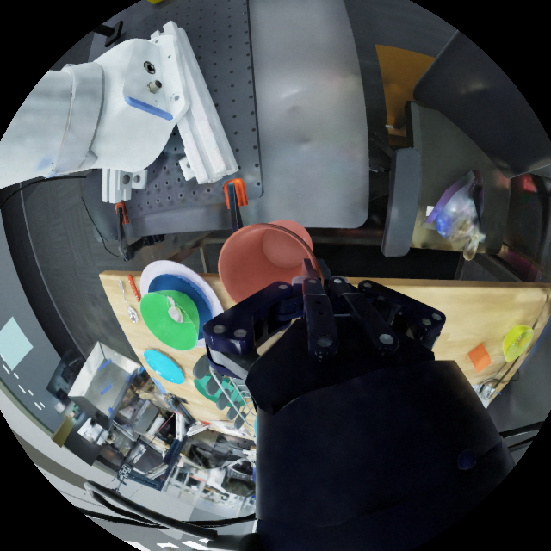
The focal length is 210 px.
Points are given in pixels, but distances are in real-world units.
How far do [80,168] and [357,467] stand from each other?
0.290 metres

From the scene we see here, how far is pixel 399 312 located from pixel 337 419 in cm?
9.1

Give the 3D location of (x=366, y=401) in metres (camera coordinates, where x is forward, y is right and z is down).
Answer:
(0.035, 0.019, 0.026)

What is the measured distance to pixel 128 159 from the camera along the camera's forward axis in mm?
188

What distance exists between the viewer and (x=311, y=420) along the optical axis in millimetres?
37

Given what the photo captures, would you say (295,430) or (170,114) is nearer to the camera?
(295,430)

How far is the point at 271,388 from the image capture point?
2.51 inches

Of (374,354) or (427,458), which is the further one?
(374,354)

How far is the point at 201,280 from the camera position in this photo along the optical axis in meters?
0.423

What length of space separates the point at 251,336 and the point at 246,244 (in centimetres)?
12.2

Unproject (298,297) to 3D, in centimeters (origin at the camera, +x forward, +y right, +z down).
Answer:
(12.1, 1.3, 1.3)

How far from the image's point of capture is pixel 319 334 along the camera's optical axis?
0.077 metres

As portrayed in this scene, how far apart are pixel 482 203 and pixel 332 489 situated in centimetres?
68.3

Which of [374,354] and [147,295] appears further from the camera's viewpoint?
[147,295]

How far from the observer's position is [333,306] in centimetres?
12.0

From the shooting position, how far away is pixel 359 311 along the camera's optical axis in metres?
0.091

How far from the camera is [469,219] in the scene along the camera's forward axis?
37.5 cm
